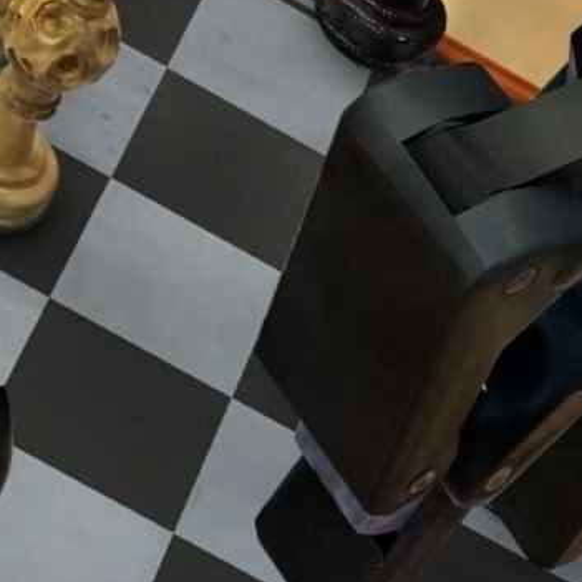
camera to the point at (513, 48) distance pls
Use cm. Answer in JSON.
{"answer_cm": 81.7}
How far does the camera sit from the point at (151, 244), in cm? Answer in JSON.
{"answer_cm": 68.7}
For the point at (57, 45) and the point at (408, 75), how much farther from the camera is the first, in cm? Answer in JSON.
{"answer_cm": 24.5}
